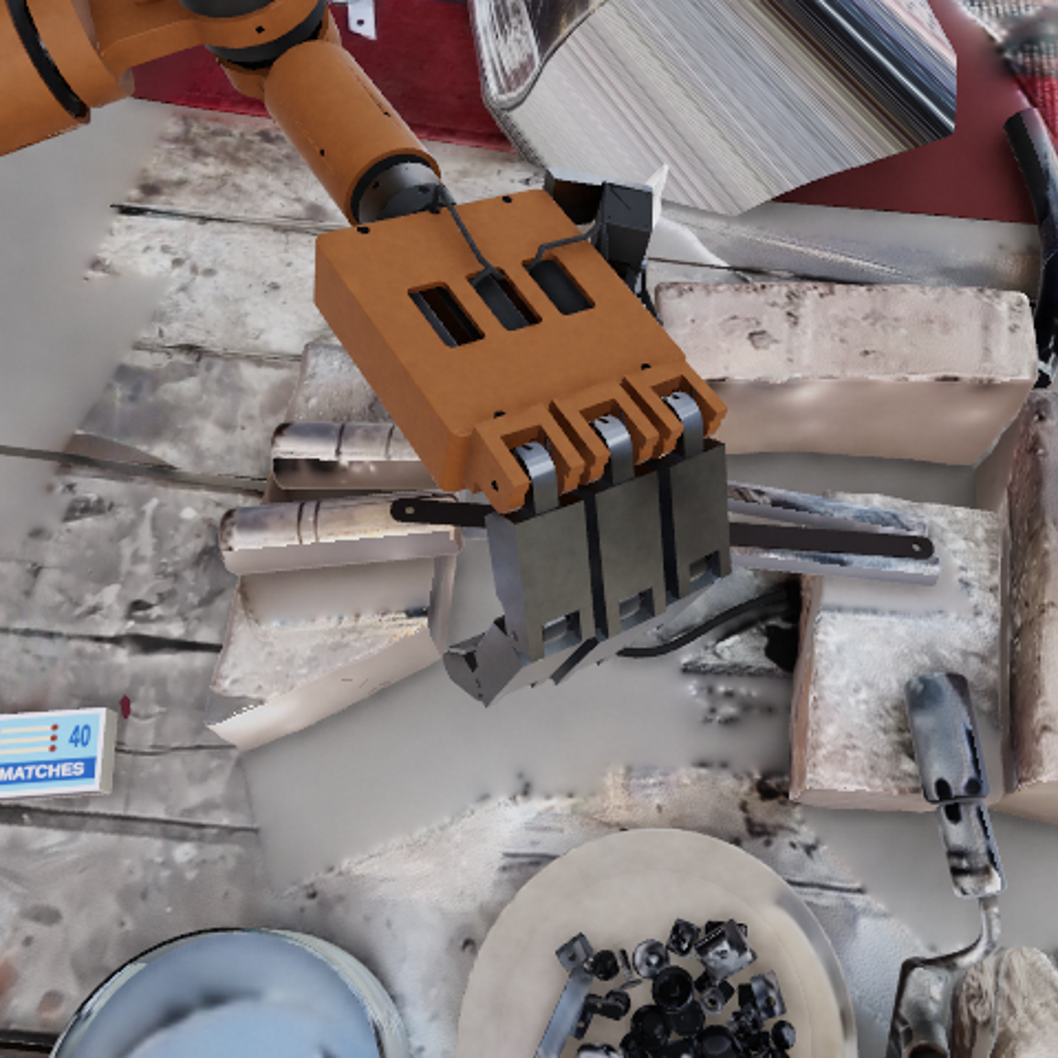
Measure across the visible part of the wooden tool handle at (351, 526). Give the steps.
Actual span ≈ 3.6 cm
Edges: (349, 498), (355, 564)
Span in the image = √((355 - 349)² + (564 - 498)²) = 66 px
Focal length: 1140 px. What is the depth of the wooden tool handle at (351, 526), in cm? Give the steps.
Depth = focal length × actual span / span in the image = 1140 × 3.6 / 66 = 62.2 cm
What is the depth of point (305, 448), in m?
0.617
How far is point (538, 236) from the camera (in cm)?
51.6
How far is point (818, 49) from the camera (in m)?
0.702
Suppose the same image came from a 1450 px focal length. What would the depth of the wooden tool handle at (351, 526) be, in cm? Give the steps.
Depth = focal length × actual span / span in the image = 1450 × 3.6 / 66 = 79.1 cm
